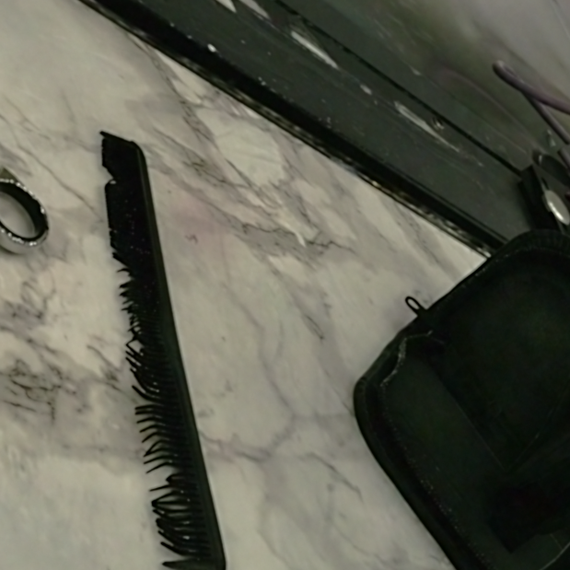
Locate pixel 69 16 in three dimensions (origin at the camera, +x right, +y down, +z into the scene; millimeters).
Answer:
(-86, -107, 480)

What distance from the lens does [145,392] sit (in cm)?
38.4

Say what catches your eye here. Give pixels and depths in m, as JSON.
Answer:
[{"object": "black comb", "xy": [138, 229], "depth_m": 0.428}]

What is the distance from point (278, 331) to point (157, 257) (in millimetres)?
69

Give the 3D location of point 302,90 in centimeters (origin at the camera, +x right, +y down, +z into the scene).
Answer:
(0.9, -10.0, 63.2)

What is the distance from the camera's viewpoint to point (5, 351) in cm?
34.5

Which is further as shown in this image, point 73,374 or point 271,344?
point 271,344

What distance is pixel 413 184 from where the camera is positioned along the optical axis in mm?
688

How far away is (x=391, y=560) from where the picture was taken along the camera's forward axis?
447 mm

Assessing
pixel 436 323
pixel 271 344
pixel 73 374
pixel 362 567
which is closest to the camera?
pixel 73 374

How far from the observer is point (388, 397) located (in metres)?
0.507

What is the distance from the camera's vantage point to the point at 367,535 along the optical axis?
0.444 m

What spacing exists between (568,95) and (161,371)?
2.633 feet

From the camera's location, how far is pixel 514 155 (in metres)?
0.863

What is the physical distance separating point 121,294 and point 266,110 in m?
0.235

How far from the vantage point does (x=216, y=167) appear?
20.01 inches

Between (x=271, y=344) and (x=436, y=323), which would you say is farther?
(x=436, y=323)

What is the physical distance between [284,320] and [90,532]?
0.545 feet
